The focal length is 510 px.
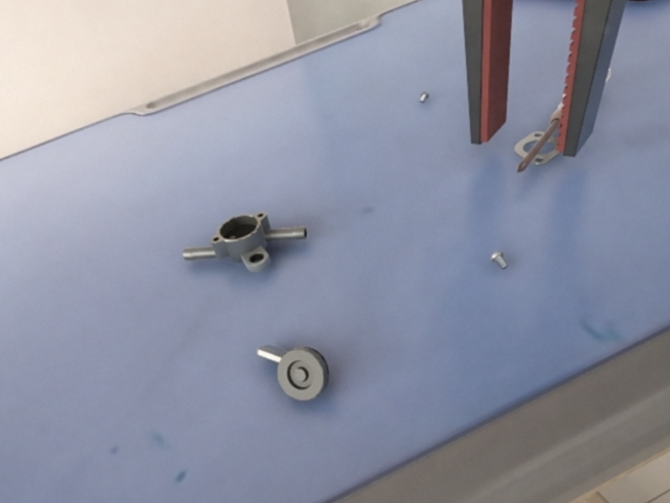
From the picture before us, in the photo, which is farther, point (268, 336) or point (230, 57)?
point (230, 57)

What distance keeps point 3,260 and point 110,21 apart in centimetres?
25.8

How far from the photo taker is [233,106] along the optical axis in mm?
378

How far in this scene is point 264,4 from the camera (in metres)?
0.484

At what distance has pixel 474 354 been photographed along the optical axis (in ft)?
0.555

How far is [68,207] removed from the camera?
0.303 metres

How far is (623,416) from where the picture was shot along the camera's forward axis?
14.8 cm

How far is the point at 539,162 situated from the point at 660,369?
11.7 cm

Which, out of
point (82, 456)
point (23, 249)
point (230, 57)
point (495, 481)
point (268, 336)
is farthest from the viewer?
point (230, 57)

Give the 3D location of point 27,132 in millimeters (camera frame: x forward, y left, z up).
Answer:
(447, 276, 105)

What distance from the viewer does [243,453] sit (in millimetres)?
153

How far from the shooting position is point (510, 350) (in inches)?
6.63

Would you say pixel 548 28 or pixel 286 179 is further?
pixel 548 28

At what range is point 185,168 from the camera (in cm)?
31.4

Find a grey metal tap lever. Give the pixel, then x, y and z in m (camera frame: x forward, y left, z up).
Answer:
[311, 372], at (0.161, 0.008, -0.039)

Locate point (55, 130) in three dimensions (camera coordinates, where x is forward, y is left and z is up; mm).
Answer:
(456, 254, 108)

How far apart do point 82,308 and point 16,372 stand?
39 millimetres

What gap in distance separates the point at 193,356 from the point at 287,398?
45 millimetres
